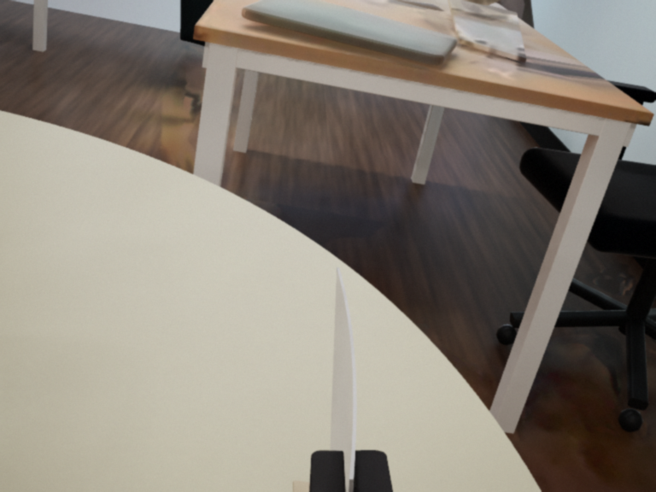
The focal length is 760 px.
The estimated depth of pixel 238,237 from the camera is 57.5 centimetres.
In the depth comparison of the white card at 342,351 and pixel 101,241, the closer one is the white card at 342,351.
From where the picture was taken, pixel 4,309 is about 43.5 centimetres away.
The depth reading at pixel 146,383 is 40.1 centimetres.
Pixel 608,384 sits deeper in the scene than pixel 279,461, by 157.4 centimetres.
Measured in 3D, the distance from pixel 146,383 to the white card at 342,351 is 21.0 centimetres.
